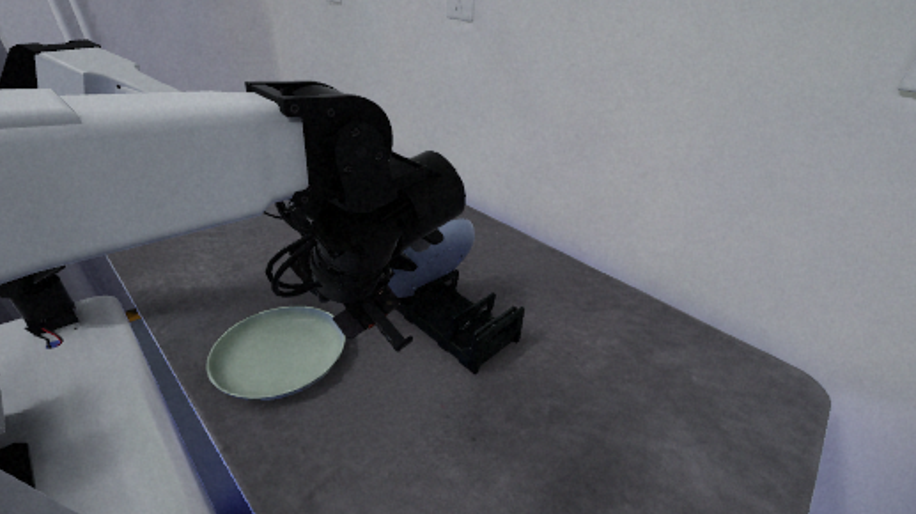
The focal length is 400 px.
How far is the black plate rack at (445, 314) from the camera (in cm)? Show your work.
Real size ≈ 18.0 cm
Opposite edges: (428, 283), (506, 347)
Size in the image = √((506 - 428)² + (347 - 283)²) = 101 px
Distance = focal length · real size / size in the image = 400 · 18.0 / 101 = 71.3 cm
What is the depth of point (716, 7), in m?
0.630
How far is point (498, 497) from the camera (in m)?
0.496
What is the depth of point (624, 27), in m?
0.728
